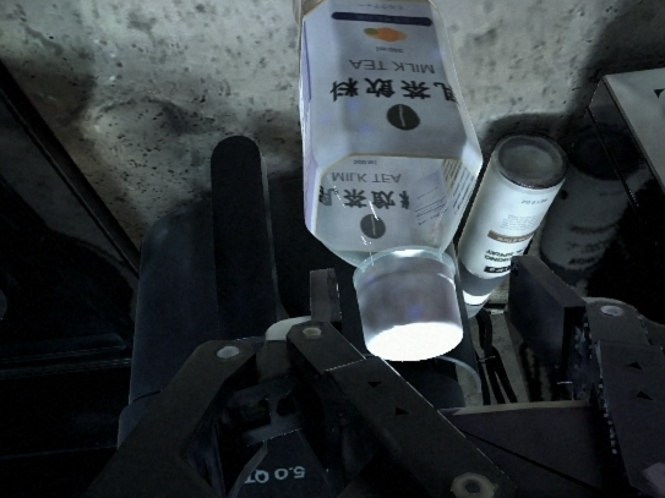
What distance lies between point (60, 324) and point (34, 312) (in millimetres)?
28

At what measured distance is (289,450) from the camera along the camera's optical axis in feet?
1.035

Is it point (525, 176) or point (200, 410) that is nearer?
point (200, 410)

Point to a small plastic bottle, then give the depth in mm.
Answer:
(363,193), 171 mm

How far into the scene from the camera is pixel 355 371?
9.7 cm

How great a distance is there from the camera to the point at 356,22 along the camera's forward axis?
0.673ft

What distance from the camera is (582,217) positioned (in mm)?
377

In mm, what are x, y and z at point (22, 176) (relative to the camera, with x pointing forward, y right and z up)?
(328, -190, 44)

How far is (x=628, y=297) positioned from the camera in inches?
12.84

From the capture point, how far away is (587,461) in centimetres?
8.3

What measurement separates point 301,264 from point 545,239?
0.706 feet

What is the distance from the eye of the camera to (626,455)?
7.5 cm

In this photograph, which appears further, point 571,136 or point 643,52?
point 571,136

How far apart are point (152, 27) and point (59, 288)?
0.235m

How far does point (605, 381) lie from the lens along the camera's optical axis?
0.299 ft

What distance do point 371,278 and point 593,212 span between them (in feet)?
0.832

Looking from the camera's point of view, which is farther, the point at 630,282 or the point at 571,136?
the point at 571,136

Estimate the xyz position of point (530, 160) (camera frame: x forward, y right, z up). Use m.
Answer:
(0.398, 0.144, 0.064)
